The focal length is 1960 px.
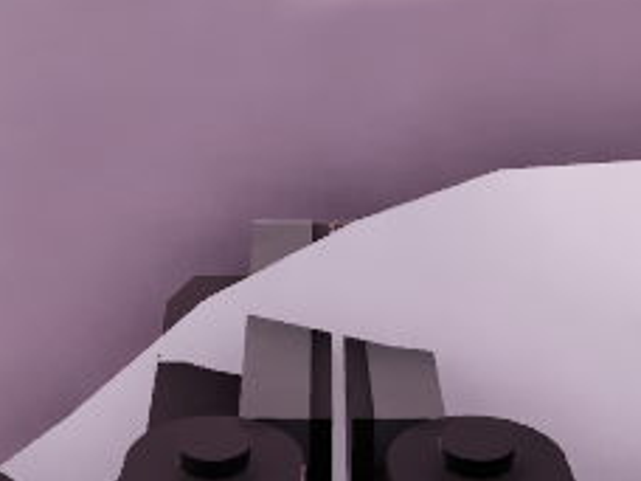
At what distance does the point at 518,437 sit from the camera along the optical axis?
0.13 m

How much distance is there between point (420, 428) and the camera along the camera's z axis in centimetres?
13.4

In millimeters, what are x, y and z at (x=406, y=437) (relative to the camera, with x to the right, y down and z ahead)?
(6, 13, 133)

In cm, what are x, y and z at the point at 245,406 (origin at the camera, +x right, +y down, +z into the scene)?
(-0.5, 1.2, 13.9)

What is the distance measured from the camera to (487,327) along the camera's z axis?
0.479ft

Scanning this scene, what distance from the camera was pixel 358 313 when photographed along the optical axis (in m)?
0.15

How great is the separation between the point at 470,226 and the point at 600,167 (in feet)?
0.04

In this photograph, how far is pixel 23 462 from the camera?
157 mm

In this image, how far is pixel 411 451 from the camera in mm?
132

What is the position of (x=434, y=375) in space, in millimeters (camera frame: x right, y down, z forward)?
(8, 10, 143)

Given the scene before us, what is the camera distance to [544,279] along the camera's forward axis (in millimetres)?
145

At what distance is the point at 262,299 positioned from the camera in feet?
0.50

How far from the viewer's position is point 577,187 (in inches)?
5.80
